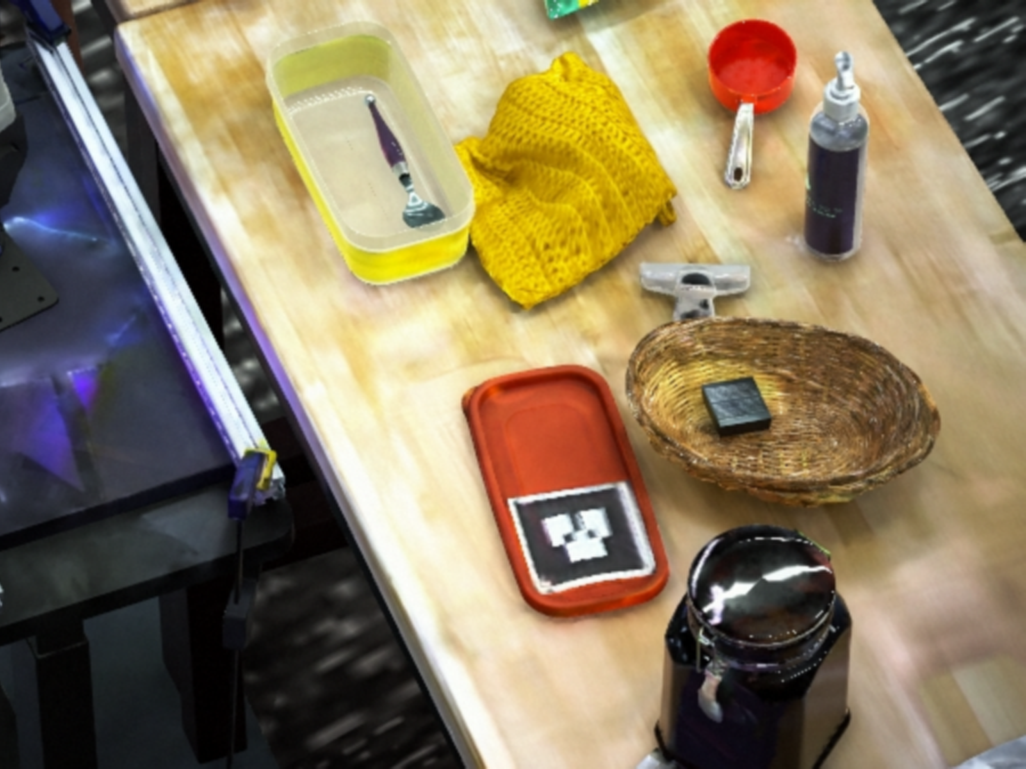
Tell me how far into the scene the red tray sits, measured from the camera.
approximately 4.25 m
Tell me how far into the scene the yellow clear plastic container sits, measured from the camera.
approximately 4.55 m
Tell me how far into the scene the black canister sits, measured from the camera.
approximately 4.00 m
